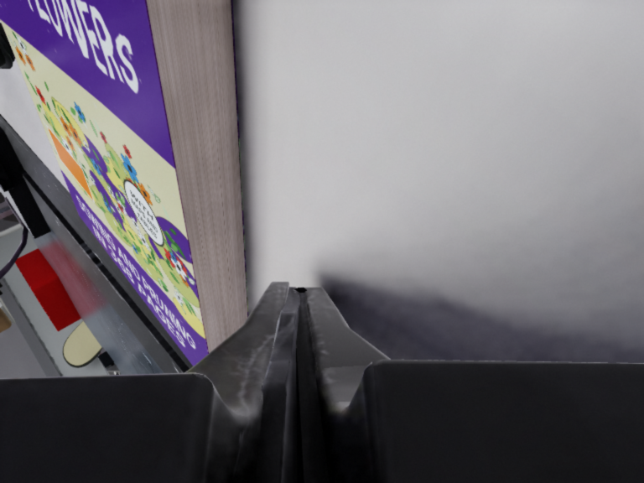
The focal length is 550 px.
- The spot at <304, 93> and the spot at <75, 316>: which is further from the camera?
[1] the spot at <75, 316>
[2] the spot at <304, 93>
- [1] the spot at <75, 316>
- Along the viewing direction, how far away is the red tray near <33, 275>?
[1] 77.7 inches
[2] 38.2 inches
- [2] 38.2 inches
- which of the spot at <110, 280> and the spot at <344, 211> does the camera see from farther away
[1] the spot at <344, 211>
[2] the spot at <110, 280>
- [2] the spot at <110, 280>
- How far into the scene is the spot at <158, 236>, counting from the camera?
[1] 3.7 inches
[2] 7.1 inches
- [2] 7.1 inches
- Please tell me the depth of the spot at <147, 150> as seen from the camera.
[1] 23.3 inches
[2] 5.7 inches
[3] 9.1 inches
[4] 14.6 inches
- [2] 5.7 inches
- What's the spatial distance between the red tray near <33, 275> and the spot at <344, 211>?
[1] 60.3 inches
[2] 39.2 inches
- [2] 39.2 inches
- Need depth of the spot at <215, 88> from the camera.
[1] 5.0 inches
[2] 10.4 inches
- [1] 5.0 inches
